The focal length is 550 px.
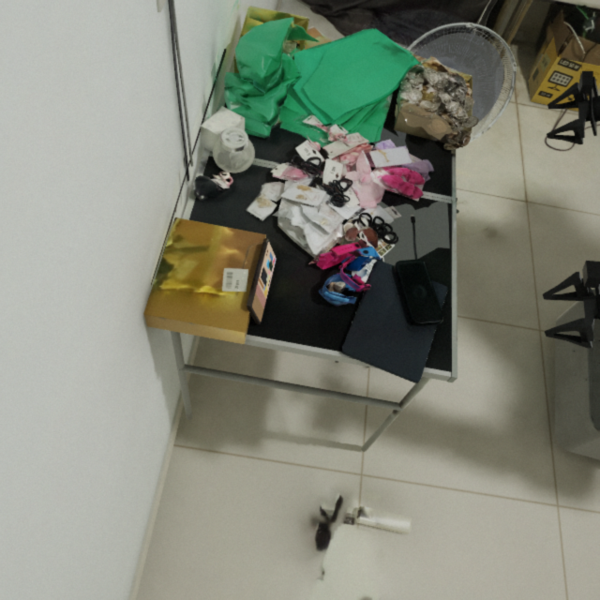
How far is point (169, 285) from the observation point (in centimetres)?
102.3

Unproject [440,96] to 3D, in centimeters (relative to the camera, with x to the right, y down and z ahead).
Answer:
(33.9, -49.4, 132.4)

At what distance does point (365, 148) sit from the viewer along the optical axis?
50.10 inches

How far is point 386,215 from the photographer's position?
1.231m

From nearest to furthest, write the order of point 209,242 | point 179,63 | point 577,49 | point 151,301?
point 179,63 < point 151,301 < point 209,242 < point 577,49

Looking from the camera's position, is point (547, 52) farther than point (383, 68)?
Yes

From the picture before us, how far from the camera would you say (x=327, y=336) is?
3.515 feet

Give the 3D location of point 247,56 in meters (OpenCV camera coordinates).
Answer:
(-0.122, -0.570, 1.280)

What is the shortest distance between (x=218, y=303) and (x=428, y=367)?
16.68 inches

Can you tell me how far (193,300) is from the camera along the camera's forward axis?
3.327ft

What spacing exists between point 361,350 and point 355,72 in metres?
0.724

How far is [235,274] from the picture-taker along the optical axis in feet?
3.452

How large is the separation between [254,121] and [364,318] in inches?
22.02

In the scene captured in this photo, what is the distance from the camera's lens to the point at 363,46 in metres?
1.407

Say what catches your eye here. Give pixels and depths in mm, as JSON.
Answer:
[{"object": "white jewelry packet", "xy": [309, 193], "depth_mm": 1202}, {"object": "white card", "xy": [378, 157], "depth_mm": 1261}, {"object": "dark blue flat case", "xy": [385, 329], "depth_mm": 1082}]

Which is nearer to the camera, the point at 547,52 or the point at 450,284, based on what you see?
the point at 450,284

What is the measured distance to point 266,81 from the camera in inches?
50.45

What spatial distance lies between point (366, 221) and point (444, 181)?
26.0 centimetres
